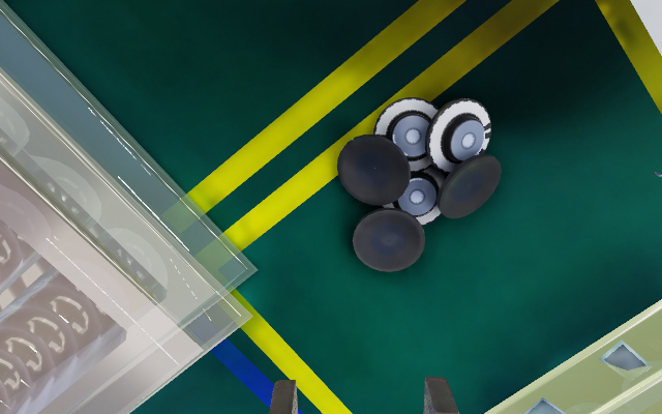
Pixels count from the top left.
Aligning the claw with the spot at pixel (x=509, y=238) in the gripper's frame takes 9.6 cm to the right and 1.9 cm up.
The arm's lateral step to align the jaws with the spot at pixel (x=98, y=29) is 13.0 cm to the left.
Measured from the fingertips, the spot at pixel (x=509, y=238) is 15.3 cm away.
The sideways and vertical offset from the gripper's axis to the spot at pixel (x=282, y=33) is 3.6 cm to the left and 13.3 cm up.
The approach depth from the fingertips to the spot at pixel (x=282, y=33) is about 11.7 cm.
